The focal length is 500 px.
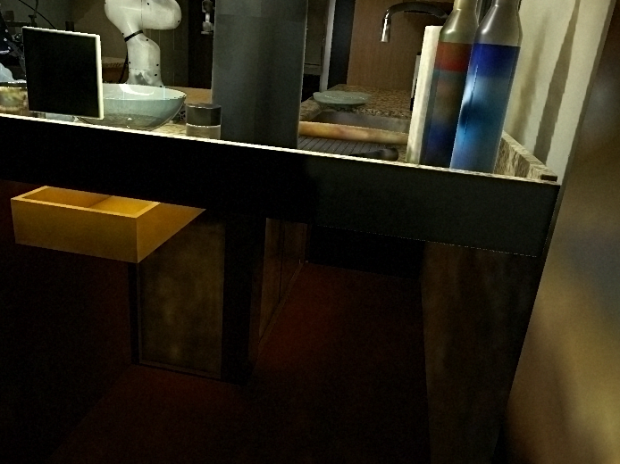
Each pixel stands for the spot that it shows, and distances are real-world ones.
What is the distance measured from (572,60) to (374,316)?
1526 mm

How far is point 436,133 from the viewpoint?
2.839 ft

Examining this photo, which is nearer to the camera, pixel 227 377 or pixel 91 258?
pixel 91 258

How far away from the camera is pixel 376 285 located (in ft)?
7.762

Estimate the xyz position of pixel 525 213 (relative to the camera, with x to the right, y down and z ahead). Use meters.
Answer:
(0.291, -0.025, 0.682)

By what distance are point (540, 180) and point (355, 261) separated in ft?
6.058

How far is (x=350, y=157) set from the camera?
71.1cm

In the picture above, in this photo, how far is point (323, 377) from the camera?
168.8 cm

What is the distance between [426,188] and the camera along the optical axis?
2.278ft

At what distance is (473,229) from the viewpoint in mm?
702

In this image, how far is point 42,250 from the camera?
113.1 centimetres

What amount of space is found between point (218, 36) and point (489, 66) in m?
0.425

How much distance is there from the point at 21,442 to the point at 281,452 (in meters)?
0.633

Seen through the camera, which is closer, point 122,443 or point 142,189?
point 142,189

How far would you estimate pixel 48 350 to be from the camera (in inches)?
47.65

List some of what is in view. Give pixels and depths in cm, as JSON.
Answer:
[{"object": "blue cylinder", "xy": [490, 74], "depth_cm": 71.3}, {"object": "wooden rolling pin", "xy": [393, 137], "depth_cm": 129.4}]

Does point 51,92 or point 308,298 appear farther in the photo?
point 308,298

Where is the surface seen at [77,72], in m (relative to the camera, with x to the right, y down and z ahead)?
(-0.341, -0.234, 0.729)
